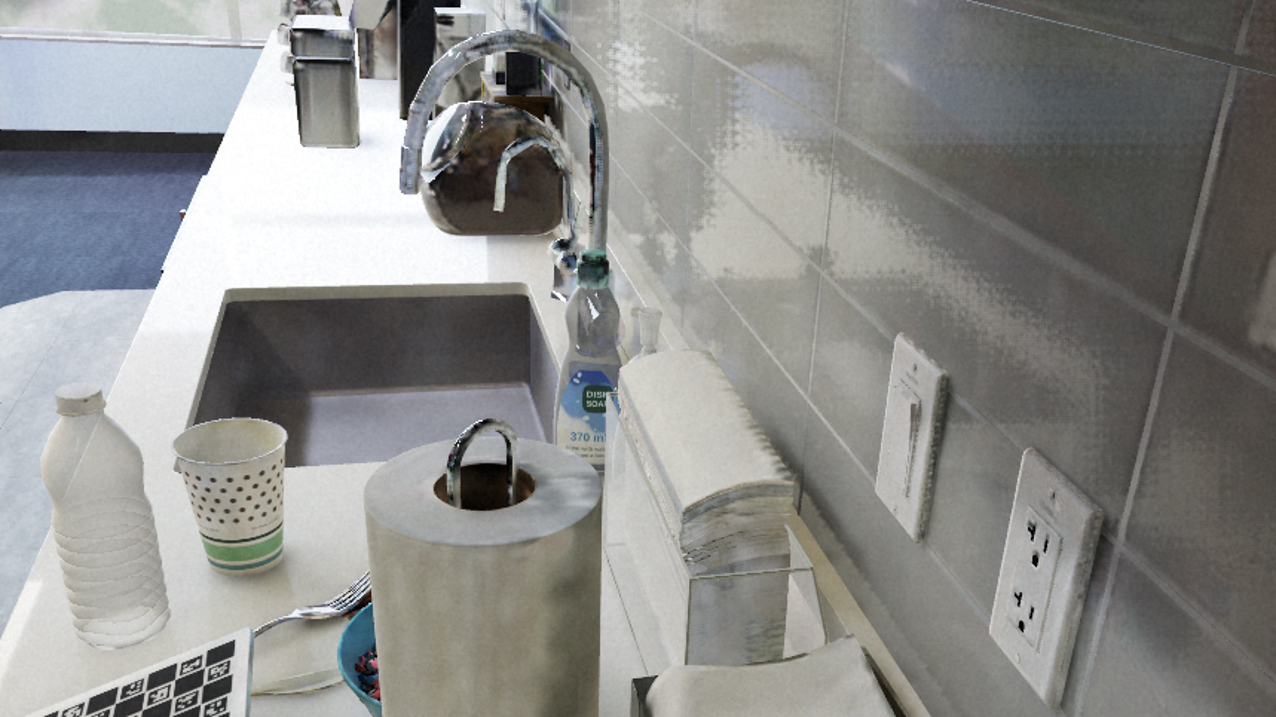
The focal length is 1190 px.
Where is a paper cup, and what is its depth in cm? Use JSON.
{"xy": [233, 503], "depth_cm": 96.4}
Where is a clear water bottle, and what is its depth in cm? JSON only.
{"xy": [82, 462], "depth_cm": 82.9}
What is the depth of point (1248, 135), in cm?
43.4
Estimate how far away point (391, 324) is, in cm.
172.4
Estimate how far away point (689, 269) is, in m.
1.25
